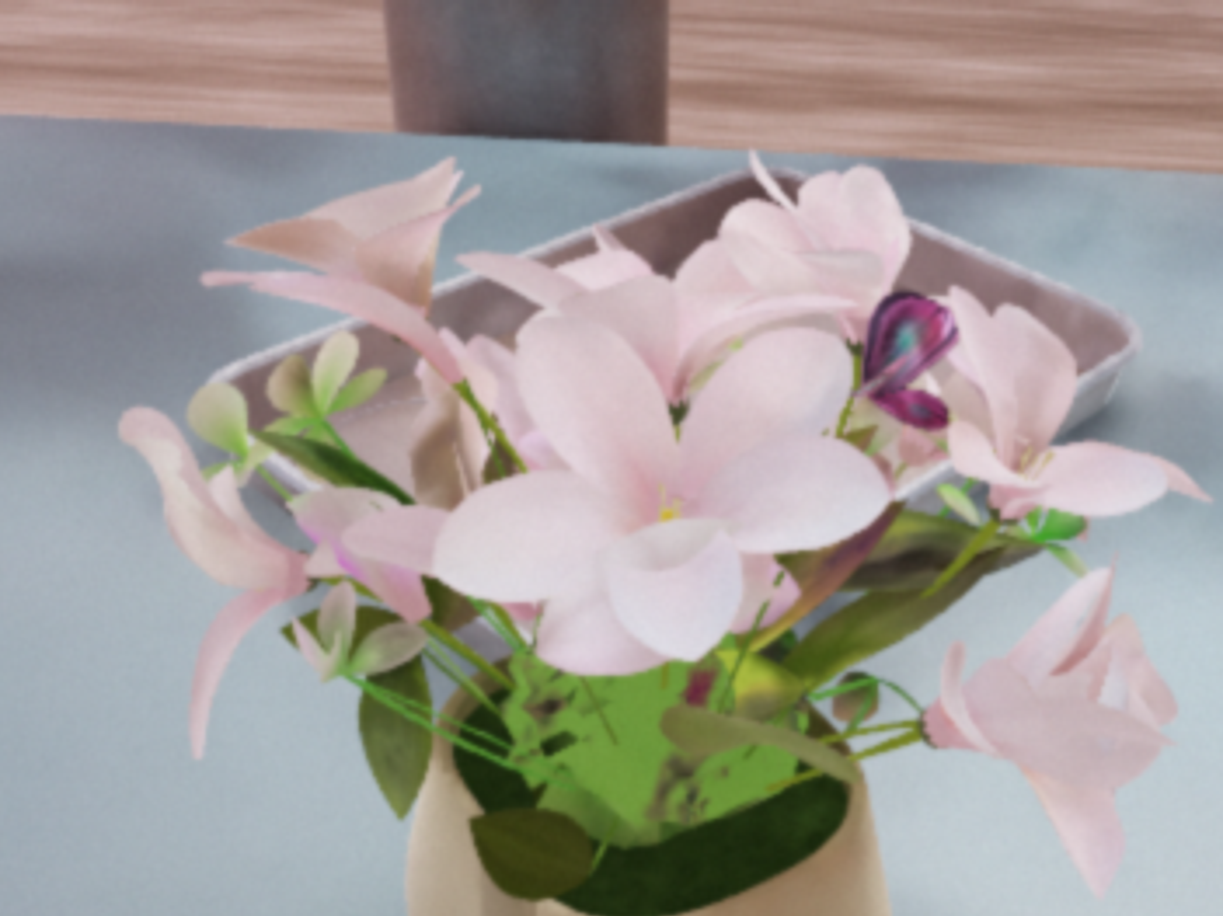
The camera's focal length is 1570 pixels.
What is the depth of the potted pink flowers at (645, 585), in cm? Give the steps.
Real size ≈ 15.4 cm
Edges: (388, 804), (979, 301)
Size in pixels = √((979 − 388)² + (804 − 301)²) = 776 px
Distance from the camera = focal length × real size / size in pixels = 1570 × 15.4 / 776 = 31.2 cm
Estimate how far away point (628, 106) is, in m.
0.852
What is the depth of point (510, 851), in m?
0.273
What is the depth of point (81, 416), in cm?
58.4
